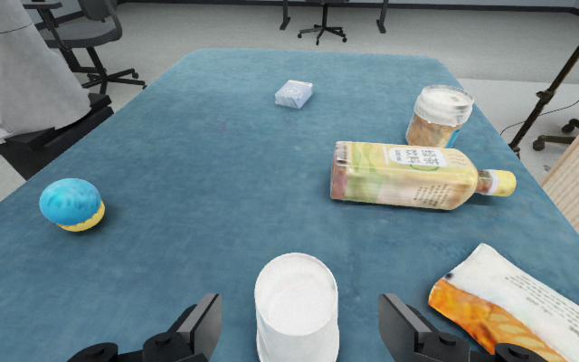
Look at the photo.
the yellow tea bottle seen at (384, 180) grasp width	72 mm
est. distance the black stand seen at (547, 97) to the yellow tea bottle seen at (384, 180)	838 mm
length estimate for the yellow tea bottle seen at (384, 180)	190 mm
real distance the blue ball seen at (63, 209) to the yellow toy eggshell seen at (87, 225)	33 mm
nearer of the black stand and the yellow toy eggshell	the yellow toy eggshell
